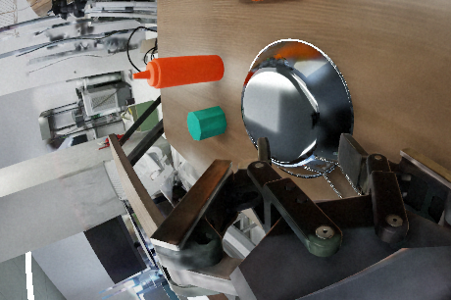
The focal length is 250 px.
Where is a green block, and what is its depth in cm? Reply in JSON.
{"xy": [197, 125], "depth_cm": 30.3}
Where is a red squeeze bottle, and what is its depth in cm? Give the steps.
Position in the image: (178, 75)
Opposite edges: (177, 56), (179, 85)
Size in the image = √((179 - 177)² + (85 - 56)²) = 29 px
Real size ≈ 3.2 cm
Depth = focal length × real size / size in the image = 250 × 3.2 / 29 = 27.6 cm
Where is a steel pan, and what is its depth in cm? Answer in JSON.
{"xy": [301, 108], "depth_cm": 19.2}
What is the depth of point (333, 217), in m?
0.086
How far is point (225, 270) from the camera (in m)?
0.072
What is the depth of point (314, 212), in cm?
8.1
